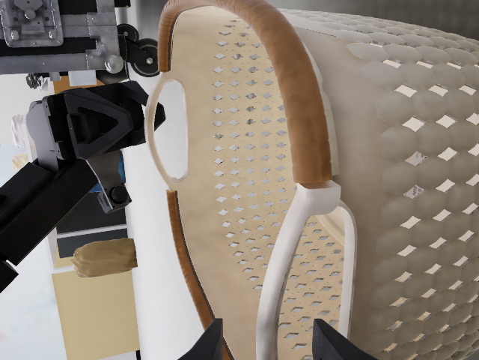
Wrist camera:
Move the end effector until it points at pixel (329,8) — how far in each direction, sideways and vertical? In centimetres, please. -> right: 7.1 centimetres, then up: 12.2 centimetres
How does the arm need to move the fingertips, in the gripper frame, to reach the laundry basket at (369,155)? In centimetres, please. -> right: 3.7 centimetres, then up: 6.3 centimetres, then forward: 1.9 centimetres
Distance the end effector must still advance to come level with pixel (293,322)? In centimetres, please. -> 13.5 centimetres
